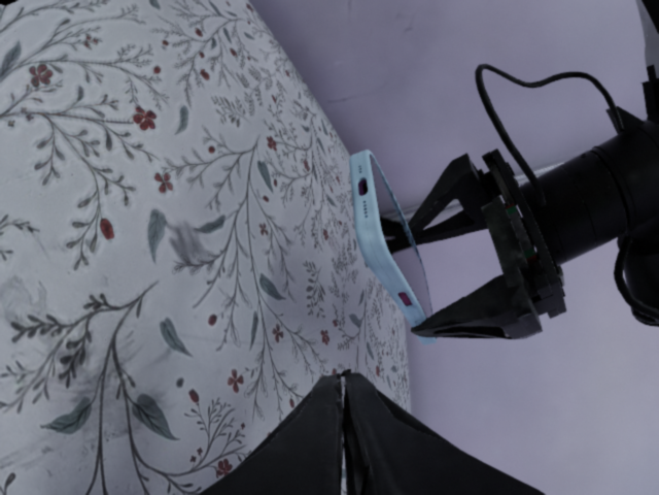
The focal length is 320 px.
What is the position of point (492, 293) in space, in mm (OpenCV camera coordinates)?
(83, 23, 145)

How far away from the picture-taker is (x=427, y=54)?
490 mm

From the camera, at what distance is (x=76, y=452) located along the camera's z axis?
0.268 feet

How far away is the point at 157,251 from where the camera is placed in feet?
0.523

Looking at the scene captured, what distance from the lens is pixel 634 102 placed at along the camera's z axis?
18.02 inches

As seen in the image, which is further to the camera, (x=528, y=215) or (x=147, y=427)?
(x=528, y=215)

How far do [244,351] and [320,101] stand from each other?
1.727ft

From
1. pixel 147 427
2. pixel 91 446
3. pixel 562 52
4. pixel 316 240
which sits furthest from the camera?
pixel 562 52

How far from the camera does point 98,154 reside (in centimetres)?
13.3

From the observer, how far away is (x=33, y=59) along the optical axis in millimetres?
93

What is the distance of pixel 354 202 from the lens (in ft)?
0.482

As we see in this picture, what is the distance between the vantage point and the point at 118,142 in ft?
0.483

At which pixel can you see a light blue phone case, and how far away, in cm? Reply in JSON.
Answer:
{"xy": [369, 225], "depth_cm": 13.5}

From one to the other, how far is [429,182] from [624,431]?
0.690m

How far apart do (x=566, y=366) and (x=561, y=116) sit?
0.537 metres

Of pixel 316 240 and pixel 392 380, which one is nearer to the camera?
pixel 316 240

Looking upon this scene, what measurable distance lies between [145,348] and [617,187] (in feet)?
0.873

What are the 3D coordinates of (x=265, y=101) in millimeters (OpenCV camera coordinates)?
(-74, -167, 331)
